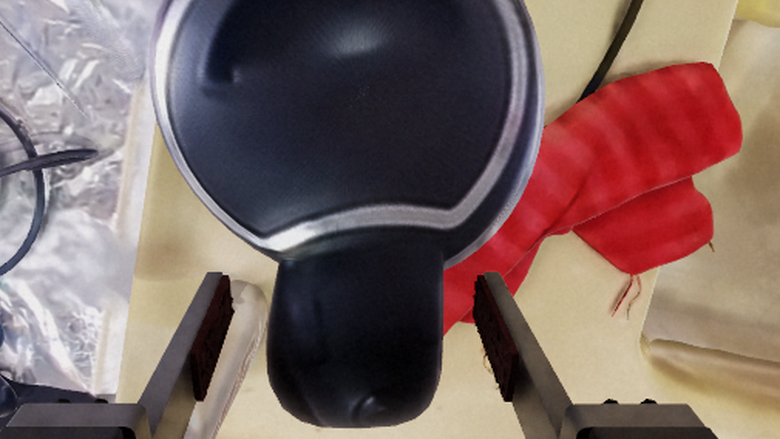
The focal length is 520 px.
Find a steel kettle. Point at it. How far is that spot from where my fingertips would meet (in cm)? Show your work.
Where the fingertips would meet: at (353, 295), depth: about 17.5 cm
Steel kettle: at (328, 65), depth: about 11.1 cm
Forward = object depth - fingertip depth = 11.1 - 17.5 = -6.4 cm
Right of the fingertips: about -0.6 cm
Down from the fingertips: about -6.2 cm
Straight-line distance = sqrt(forward^2 + right^2 + down^2) = sqrt((-6.4)^2 + (-0.6)^2 + (-6.2)^2) = 8.9 cm
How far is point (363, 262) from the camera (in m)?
0.126
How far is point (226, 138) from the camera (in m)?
0.115
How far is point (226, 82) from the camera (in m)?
0.112
